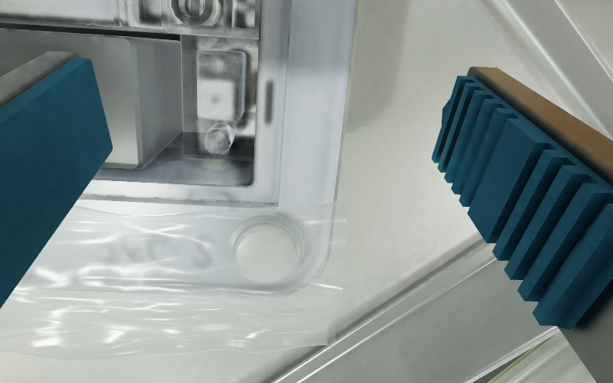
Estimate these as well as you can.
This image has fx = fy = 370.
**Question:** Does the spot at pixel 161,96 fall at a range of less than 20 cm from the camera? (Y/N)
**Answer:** Y

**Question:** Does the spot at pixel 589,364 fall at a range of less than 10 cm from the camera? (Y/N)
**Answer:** Y

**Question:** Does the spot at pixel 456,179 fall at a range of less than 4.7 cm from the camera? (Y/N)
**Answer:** N

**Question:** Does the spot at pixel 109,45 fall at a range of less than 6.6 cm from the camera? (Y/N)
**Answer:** N

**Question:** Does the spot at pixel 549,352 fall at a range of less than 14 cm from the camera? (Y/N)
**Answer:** N

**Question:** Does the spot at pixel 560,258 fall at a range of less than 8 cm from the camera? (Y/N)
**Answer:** Y

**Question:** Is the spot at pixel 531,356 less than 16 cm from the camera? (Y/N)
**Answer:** N

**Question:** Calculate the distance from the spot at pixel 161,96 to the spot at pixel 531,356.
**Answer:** Straight line: 32.1 cm.

